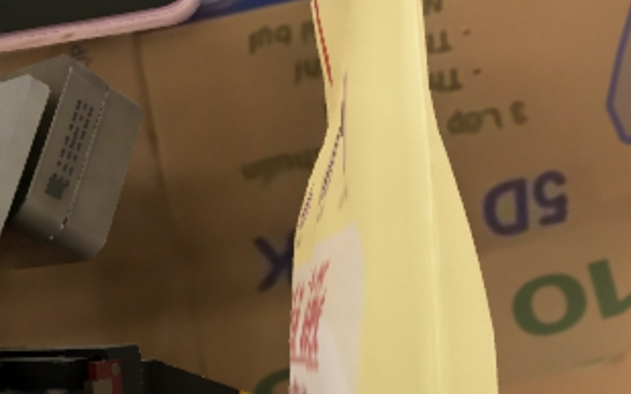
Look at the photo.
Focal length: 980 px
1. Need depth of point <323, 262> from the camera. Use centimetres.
19cm
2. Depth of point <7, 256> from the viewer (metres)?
0.22m
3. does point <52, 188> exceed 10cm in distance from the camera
yes
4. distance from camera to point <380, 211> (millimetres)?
157mm
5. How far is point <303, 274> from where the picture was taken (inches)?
9in
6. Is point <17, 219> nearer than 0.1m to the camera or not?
no
